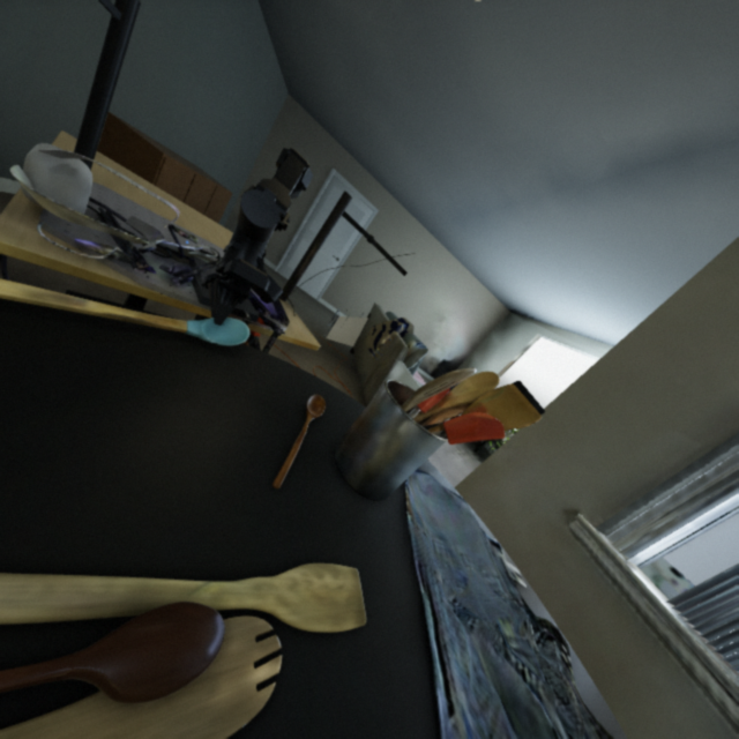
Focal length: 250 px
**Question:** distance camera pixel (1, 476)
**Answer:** It's roughly 18.0 cm from the lens.

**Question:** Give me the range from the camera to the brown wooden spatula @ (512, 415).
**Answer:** The brown wooden spatula @ (512, 415) sits about 37.9 cm away.

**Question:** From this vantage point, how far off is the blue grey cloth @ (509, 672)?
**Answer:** I'd say 29.1 cm.

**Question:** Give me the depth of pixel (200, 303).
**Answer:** Close to 57.8 cm.

